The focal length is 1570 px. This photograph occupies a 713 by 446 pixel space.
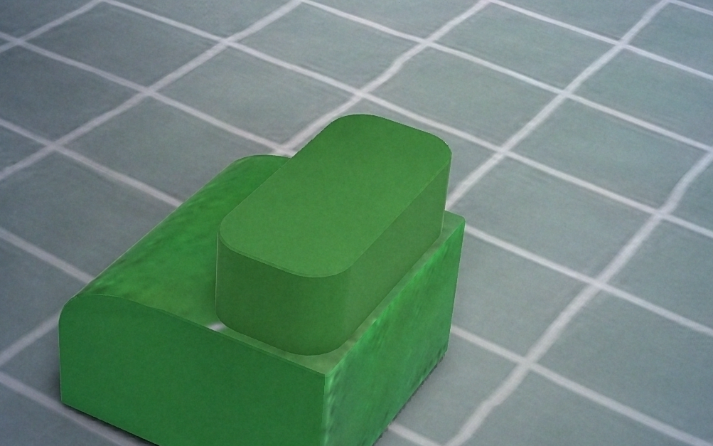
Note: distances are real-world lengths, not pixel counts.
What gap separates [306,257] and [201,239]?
0.141 ft

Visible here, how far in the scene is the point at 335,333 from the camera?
0.300 metres

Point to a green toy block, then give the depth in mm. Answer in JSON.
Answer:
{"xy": [268, 319], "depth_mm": 299}

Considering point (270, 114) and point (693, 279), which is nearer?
point (693, 279)

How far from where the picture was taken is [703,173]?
1.441 ft

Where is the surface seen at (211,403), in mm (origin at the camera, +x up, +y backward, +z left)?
(-36, -316, 29)

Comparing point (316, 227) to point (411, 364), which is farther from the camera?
point (411, 364)

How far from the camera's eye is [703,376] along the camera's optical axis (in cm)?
36.7

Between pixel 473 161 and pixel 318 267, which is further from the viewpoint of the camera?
pixel 473 161

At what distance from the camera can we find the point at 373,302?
31.2 centimetres

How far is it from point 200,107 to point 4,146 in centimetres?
5.8

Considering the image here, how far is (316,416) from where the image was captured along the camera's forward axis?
0.994 ft

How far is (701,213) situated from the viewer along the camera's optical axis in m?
0.423

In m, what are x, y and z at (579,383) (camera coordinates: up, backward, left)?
(-0.037, -0.361, -0.051)

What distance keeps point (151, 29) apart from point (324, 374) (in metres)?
0.212

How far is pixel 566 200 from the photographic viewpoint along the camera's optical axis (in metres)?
0.423

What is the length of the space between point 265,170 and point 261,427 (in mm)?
68

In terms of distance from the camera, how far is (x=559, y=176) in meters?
0.433
